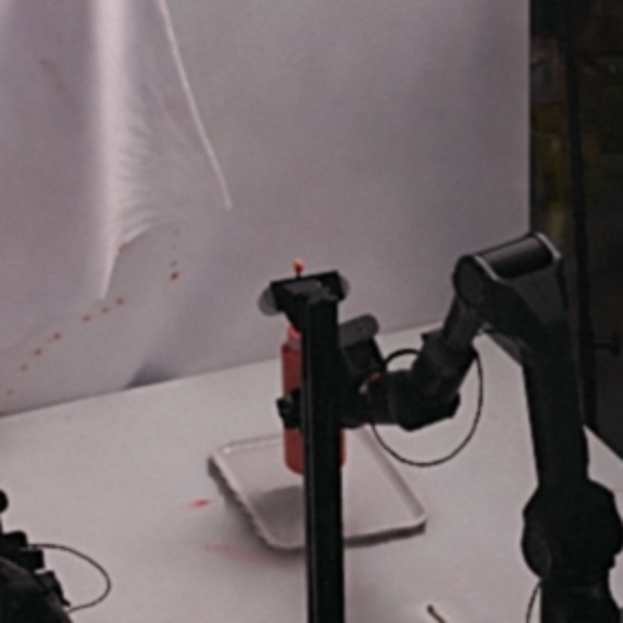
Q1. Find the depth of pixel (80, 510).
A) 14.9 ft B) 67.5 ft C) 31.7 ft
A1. A

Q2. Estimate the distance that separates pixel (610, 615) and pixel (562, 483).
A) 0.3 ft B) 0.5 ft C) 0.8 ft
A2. B

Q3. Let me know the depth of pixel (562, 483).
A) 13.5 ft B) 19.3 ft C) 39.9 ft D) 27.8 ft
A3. A

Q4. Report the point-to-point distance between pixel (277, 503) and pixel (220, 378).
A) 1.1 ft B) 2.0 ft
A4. A

